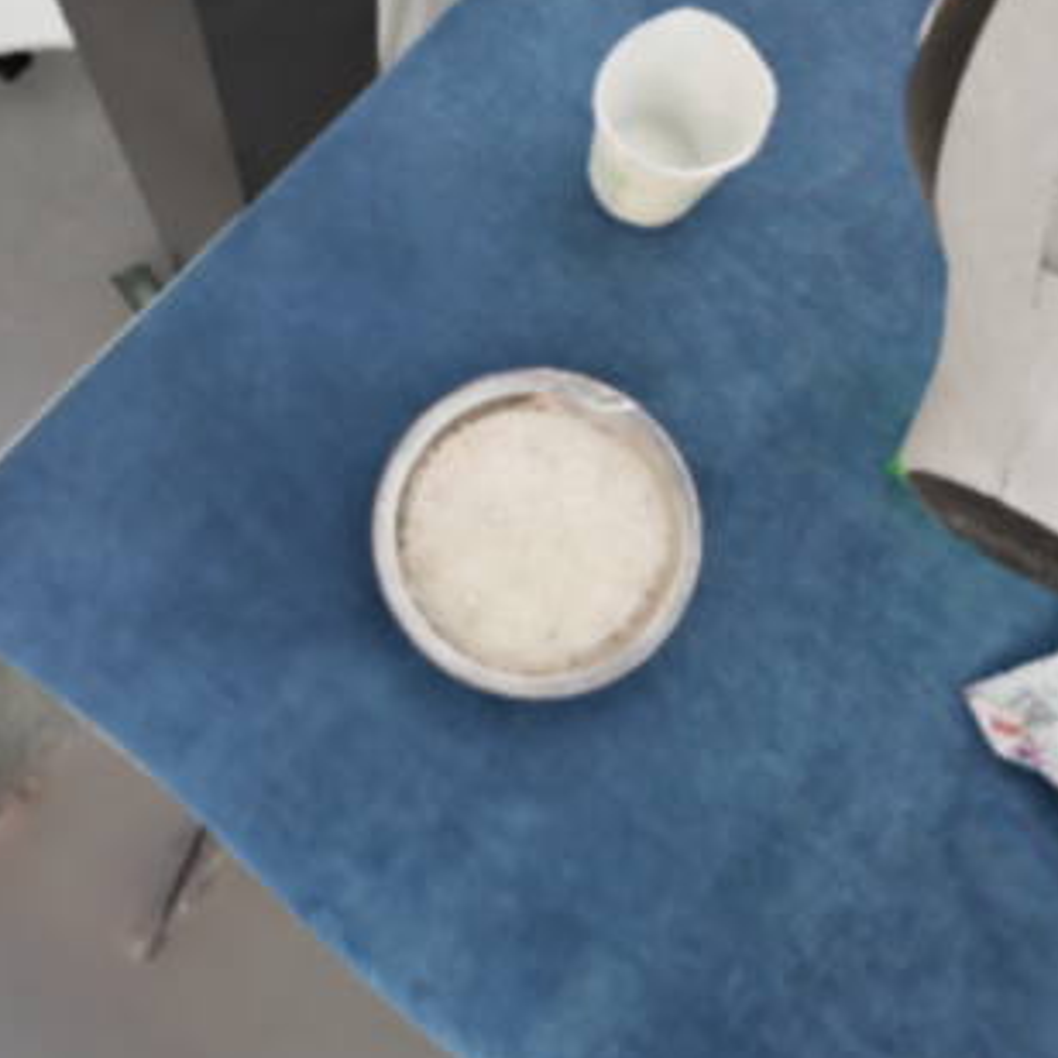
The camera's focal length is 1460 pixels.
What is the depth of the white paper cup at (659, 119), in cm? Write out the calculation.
Actual span ≈ 9.3 cm
Edges: (591, 175), (752, 45)
Apparent span = √((752 − 591)² + (175 − 45)²) = 207 px
Distance = focal length × actual span / apparent span = 1460 × 9.3 / 207 = 65.6 cm
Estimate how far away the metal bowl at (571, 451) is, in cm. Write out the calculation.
Actual span ≈ 13.5 cm
Edges: (535, 368), (535, 699)
Apparent span = 699 − 368 = 331 px
Distance = focal length × actual span / apparent span = 1460 × 13.5 / 331 = 59.5 cm
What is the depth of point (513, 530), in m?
0.607
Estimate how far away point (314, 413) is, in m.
0.626
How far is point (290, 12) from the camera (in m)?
0.842
